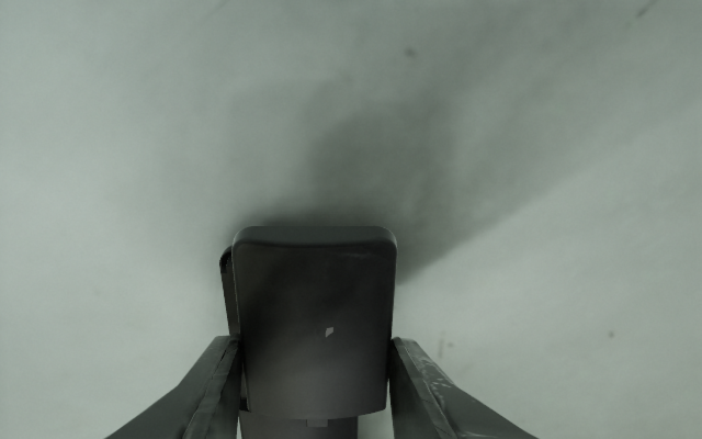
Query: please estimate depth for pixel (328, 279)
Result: 12.5 cm
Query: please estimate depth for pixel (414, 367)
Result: 11.5 cm
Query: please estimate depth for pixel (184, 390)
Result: 10.0 cm
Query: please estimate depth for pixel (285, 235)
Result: 12.3 cm
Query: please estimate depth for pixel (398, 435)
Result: 12.7 cm
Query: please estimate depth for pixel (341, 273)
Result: 12.4 cm
